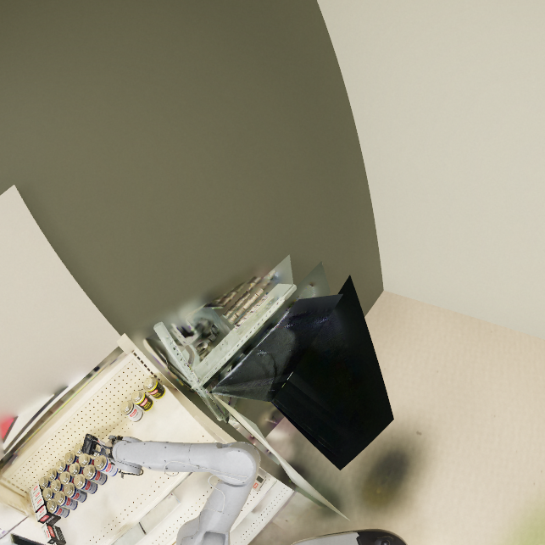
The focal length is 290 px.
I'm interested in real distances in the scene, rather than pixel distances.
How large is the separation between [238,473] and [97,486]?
0.766 m

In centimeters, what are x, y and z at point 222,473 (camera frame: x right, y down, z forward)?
(-12.0, 47.8, 57.3)

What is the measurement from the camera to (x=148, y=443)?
62.2cm

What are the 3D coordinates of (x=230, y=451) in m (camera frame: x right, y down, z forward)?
(-0.101, 0.423, 0.596)

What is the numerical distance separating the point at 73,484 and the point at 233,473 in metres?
0.809

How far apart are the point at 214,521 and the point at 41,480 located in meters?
0.947

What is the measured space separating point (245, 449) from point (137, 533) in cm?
95.1

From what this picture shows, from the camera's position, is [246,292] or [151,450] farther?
[246,292]

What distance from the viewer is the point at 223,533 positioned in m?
0.534

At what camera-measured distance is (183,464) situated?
0.596 meters

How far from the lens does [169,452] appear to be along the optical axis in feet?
1.992

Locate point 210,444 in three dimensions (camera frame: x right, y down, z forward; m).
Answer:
(-0.158, 0.435, 0.638)

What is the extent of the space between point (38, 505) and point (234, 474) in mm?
1039

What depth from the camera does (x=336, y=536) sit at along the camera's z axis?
3.346 feet

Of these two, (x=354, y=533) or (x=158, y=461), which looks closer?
(x=158, y=461)

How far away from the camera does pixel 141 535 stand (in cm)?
82.5

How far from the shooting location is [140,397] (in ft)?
3.409

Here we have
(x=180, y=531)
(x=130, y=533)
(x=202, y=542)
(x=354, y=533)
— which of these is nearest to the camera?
(x=202, y=542)

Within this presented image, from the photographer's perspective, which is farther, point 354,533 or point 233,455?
point 354,533

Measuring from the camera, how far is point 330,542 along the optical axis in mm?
999

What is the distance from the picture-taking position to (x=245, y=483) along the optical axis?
0.568 meters

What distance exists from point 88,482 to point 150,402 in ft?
1.505

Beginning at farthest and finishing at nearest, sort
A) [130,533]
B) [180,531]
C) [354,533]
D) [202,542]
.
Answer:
[354,533] → [130,533] → [180,531] → [202,542]
